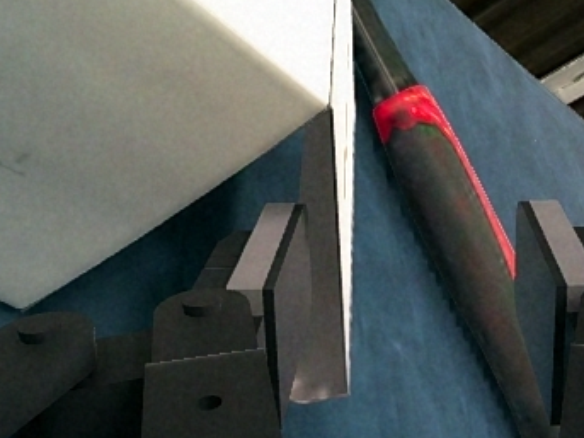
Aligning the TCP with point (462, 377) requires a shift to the right.
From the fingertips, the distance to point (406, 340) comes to one hundred thirty-two millimetres.
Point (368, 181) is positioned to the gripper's left.
